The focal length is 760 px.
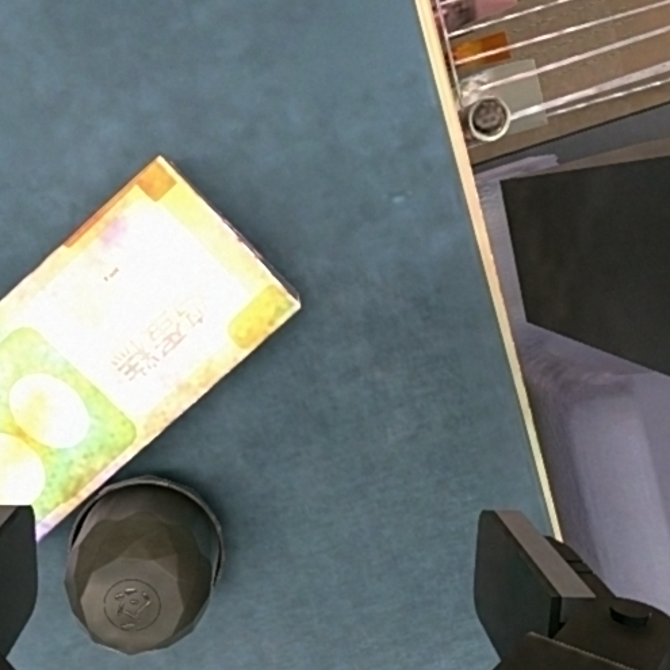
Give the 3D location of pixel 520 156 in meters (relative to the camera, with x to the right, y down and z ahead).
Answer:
(0.226, -0.219, 0.961)

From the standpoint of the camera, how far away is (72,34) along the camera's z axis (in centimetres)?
36.7

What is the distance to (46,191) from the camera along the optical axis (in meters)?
0.377

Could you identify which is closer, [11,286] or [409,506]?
[11,286]

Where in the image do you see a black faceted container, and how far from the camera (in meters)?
(114, 581), 0.336 meters

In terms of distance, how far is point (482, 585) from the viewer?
144 millimetres

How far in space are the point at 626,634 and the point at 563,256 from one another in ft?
1.837

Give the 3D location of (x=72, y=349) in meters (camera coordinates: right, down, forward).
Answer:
(-0.121, 0.007, 0.341)

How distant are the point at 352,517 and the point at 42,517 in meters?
0.166

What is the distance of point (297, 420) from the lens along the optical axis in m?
0.409

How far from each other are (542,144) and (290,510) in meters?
0.696

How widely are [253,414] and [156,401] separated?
0.071m

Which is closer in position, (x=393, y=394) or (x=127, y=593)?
(x=127, y=593)

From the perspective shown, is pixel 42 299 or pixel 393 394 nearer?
pixel 42 299

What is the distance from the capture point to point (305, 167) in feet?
1.278

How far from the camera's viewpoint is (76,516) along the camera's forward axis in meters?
0.404

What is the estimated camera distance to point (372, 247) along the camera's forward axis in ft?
1.311

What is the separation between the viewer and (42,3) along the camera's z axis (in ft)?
1.194
